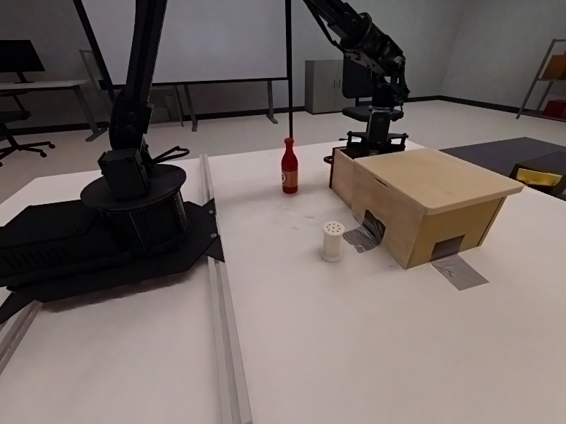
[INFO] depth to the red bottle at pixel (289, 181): 455 mm
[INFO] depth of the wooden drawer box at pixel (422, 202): 245 mm
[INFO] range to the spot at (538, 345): 224 mm
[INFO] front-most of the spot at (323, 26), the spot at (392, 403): The spot at (392, 403)
